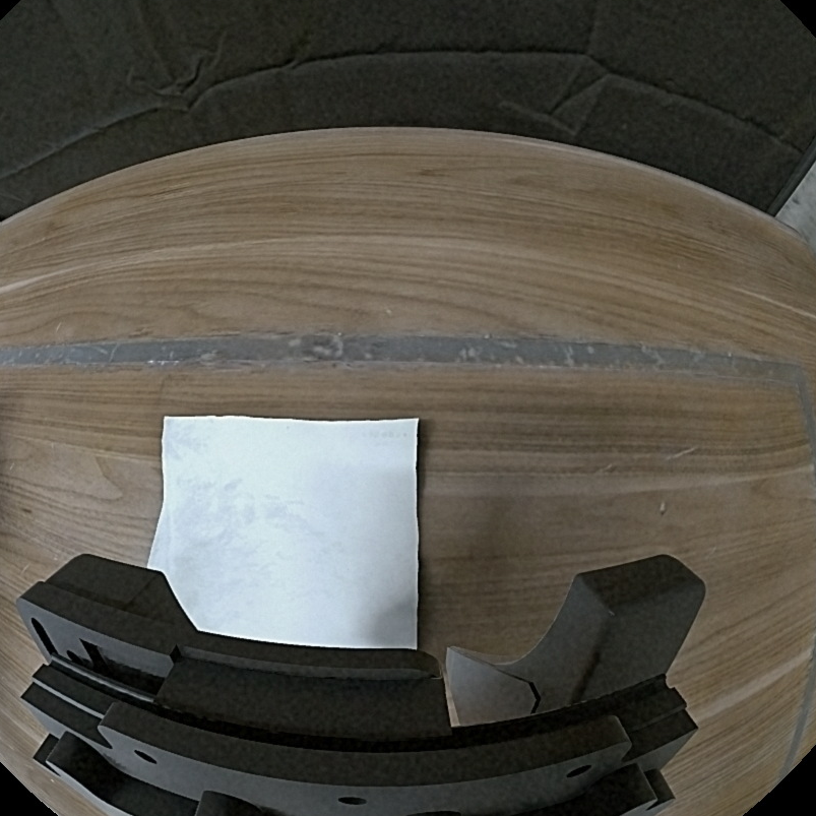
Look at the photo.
Horizontal and vertical move so the jaws point at the surface at (188, 276) in centimeters? 15.1 cm left, 17.5 cm up
Compute the left/right, up/down and forward/back components of the move to the surface at (146, 548), in the hand frame. Answer in centimeters. 14.5 cm left, 0.4 cm up, 5.9 cm forward
Before grasping the surface at (727, 303), what lateral and vertical alignment move is needed in centimeters? 30.4 cm right, 16.7 cm up
In the approach direction, what's the distance between the fingertips and the surface at (188, 276) in centimeters? 15.8 cm
how far ahead along the gripper direction is the surface at (727, 303)
Answer in centimeters. 13.1 cm
